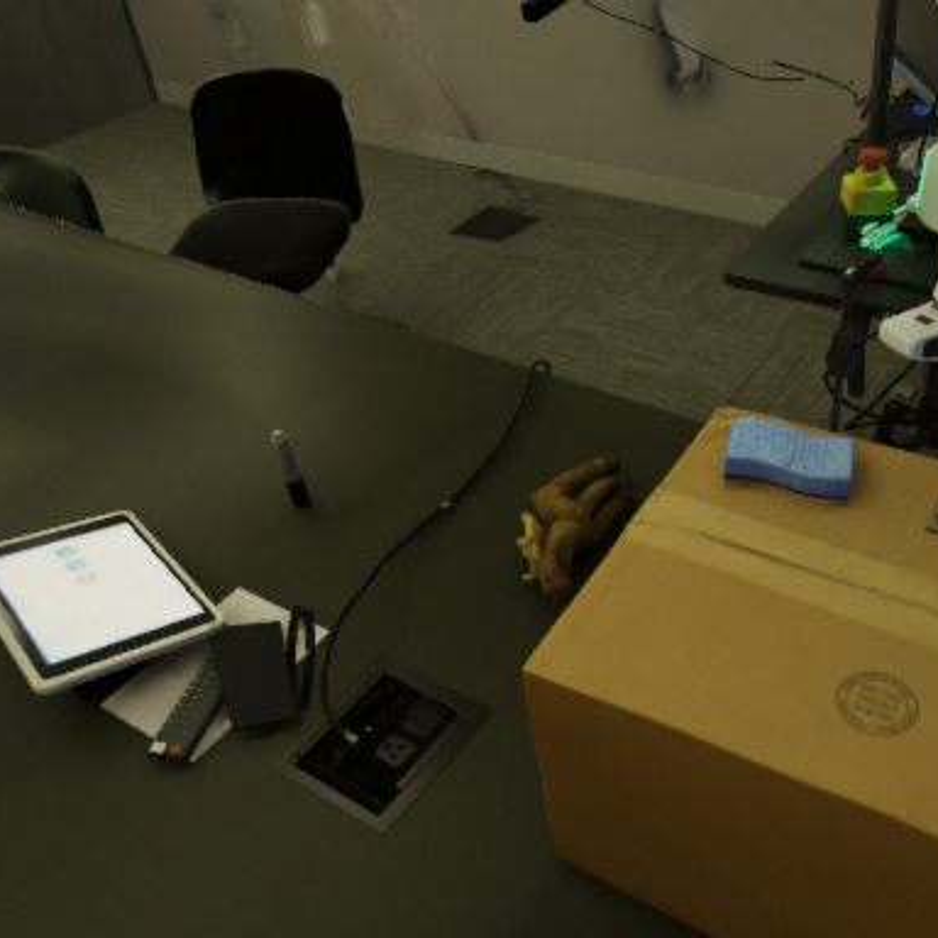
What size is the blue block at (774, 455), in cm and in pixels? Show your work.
Actual size ~ 10.5 cm
Edge pixels: (728, 446), (852, 471)
Size in pixels = sqrt((852 - 728)**2 + (471 - 446)**2) = 126 px
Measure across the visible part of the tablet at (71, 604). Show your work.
Actual size ~ 19.5 cm
Edge pixels: (2, 639), (170, 555)
Size in pixels = sqrt((170 - 2)**2 + (639 - 555)**2) = 188 px
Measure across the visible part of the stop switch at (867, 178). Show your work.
Actual size ~ 10.0 cm
Edge pixels: (867, 146), (867, 224)
Size in pixels = 224 - 146 = 78 px
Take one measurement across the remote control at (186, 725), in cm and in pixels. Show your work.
Actual size ~ 9.4 cm
Edge pixels: (164, 759), (218, 679)
Size in pixels = sqrt((218 - 164)**2 + (759 - 679)**2) = 97 px
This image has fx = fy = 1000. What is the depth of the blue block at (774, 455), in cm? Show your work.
Distance = focal length * actual size / size in pixels = 1000 * 10.5 / 126 = 83.3 cm
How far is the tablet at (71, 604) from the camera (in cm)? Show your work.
Distance = focal length * actual size / size in pixels = 1000 * 19.5 / 188 = 103.7 cm
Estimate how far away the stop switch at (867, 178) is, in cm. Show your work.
Distance = focal length * actual size / size in pixels = 1000 * 10.0 / 78 = 128.2 cm
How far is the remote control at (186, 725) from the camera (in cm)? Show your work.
Distance = focal length * actual size / size in pixels = 1000 * 9.4 / 97 = 96.9 cm
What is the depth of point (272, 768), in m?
0.970
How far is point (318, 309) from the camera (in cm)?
167.6
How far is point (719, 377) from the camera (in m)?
2.740
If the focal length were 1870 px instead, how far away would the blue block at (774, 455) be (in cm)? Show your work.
Distance = focal length * actual size / size in pixels = 1870 * 10.5 / 126 = 155.8 cm
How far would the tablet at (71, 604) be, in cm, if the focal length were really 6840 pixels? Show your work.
Distance = focal length * actual size / size in pixels = 6840 * 19.5 / 188 = 709.5 cm
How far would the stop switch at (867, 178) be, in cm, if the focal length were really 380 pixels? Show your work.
Distance = focal length * actual size / size in pixels = 380 * 10.0 / 78 = 48.7 cm
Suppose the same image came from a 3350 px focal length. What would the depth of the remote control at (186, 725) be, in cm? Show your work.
Distance = focal length * actual size / size in pixels = 3350 * 9.4 / 97 = 324.6 cm
